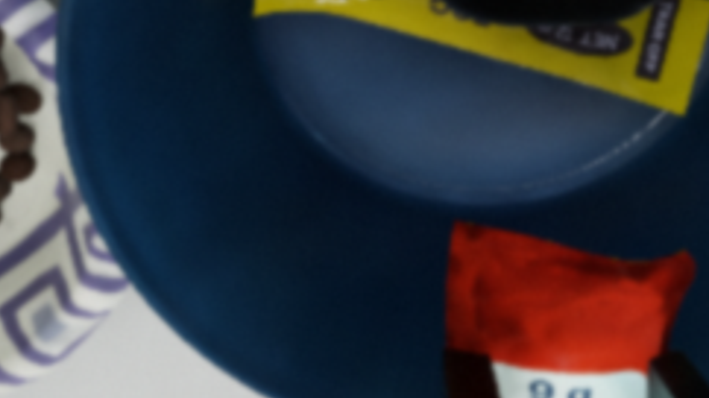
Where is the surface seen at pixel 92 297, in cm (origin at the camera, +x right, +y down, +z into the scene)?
(-6.5, 2.4, 25.1)

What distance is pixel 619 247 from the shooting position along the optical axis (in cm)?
25.5

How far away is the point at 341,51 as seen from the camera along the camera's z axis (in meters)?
0.249

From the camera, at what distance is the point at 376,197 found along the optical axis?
265 mm

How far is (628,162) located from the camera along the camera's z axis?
0.861 ft

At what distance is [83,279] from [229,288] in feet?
0.141

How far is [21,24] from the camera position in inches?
8.27

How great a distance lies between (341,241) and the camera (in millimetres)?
254

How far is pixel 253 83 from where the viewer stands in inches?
9.59

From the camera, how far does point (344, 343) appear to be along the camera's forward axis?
9.50 inches

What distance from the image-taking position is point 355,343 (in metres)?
0.243

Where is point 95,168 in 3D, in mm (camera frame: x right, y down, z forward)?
(-51, -6, 198)

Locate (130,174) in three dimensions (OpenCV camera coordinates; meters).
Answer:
(-0.046, -0.005, 0.207)
